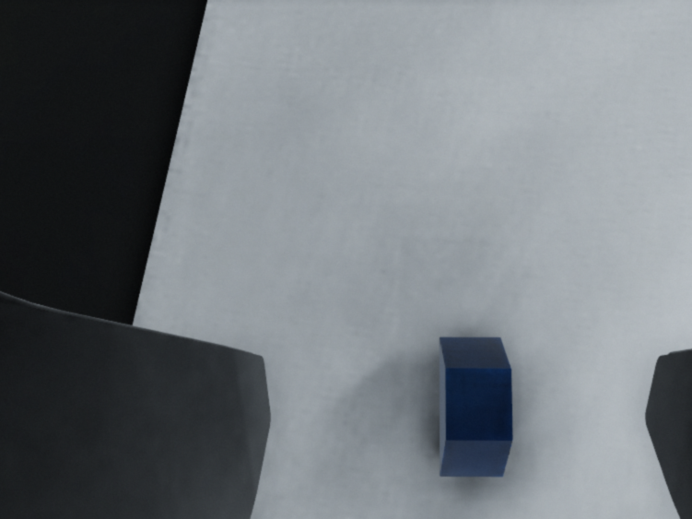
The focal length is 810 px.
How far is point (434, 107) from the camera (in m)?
0.147
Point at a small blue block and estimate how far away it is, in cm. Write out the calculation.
Pixel: (480, 361)
Edges: (476, 337), (476, 476)
Span in the image = 476 - 337 = 139 px
Actual span: about 2.1 cm
Depth = focal length * actual span / span in the image = 810 * 2.1 / 139 = 12.2 cm
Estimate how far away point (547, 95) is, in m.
0.147
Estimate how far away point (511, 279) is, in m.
0.141
